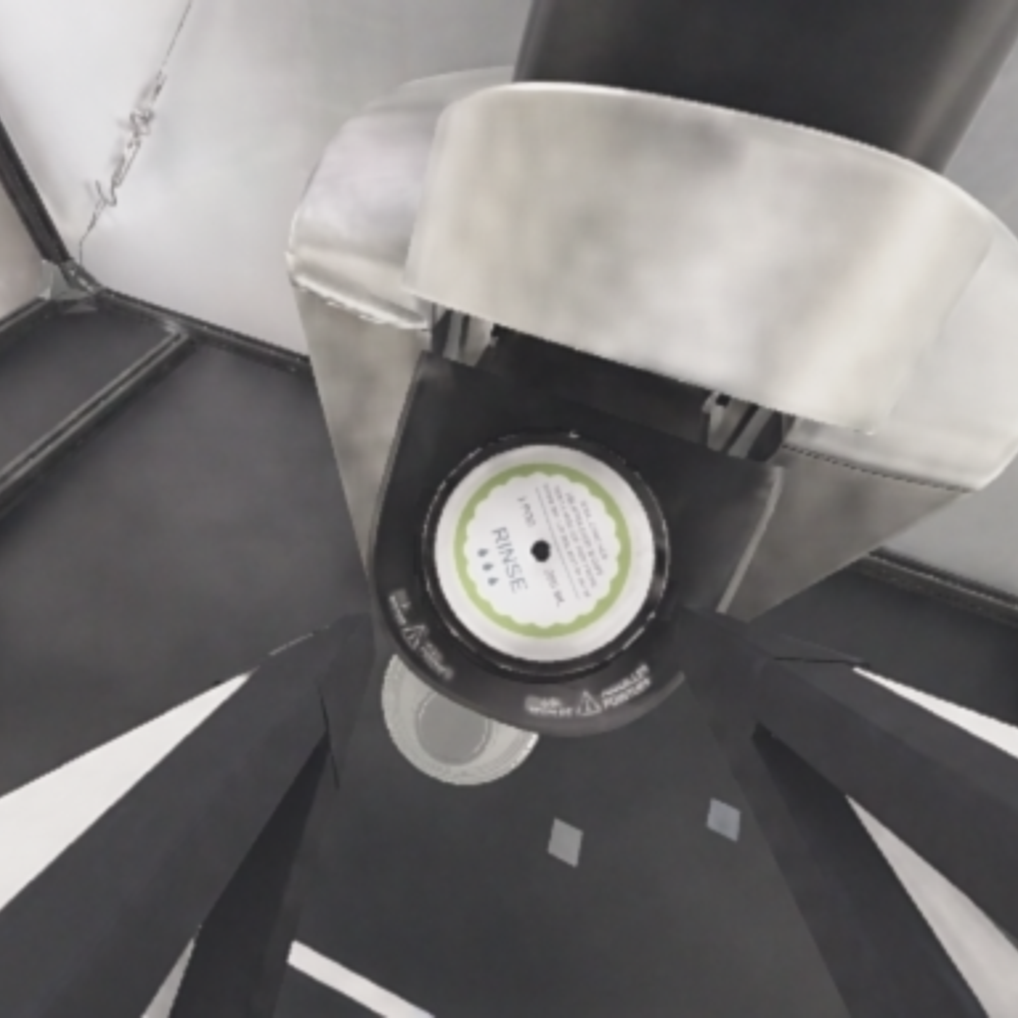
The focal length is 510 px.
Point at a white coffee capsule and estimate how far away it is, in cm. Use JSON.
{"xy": [510, 589], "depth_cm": 12.0}
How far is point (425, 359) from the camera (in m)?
0.141
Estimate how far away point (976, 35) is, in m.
0.063
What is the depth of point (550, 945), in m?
0.294
